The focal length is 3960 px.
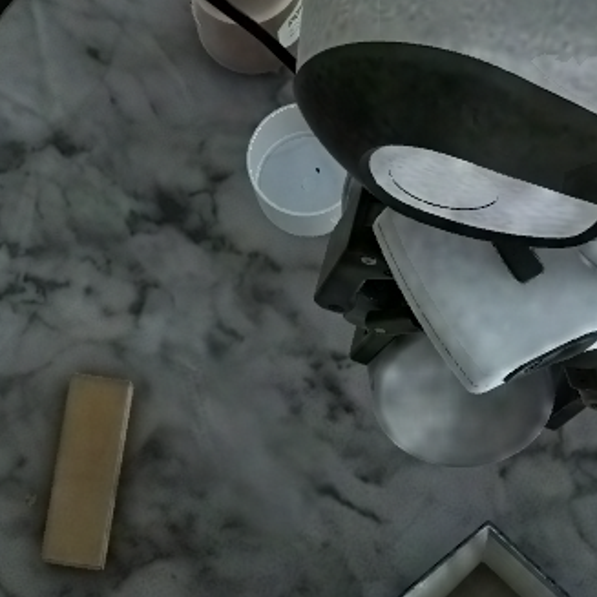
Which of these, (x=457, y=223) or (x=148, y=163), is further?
(x=148, y=163)

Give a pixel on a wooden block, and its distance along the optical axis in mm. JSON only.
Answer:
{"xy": [90, 409], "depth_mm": 1584}

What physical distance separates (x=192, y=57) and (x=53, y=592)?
0.226 metres

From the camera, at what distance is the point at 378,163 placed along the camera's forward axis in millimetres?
1130

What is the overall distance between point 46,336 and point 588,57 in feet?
1.790

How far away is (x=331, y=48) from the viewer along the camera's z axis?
111.3 cm

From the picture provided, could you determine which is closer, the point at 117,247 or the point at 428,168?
the point at 428,168

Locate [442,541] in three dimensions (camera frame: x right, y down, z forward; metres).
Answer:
(0.058, 0.097, 1.584)

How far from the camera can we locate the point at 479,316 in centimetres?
120.2

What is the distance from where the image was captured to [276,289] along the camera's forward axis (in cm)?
160.5

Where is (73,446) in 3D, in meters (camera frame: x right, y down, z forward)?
(-0.090, 0.059, 1.581)

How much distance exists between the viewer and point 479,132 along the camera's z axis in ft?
3.617

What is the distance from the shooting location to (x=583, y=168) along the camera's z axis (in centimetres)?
111.2

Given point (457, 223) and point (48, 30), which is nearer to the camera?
point (457, 223)

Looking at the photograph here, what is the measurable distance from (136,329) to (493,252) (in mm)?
419

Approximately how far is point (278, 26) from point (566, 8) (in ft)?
1.542

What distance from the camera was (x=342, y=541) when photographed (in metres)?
1.585

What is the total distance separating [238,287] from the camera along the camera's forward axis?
5.268ft
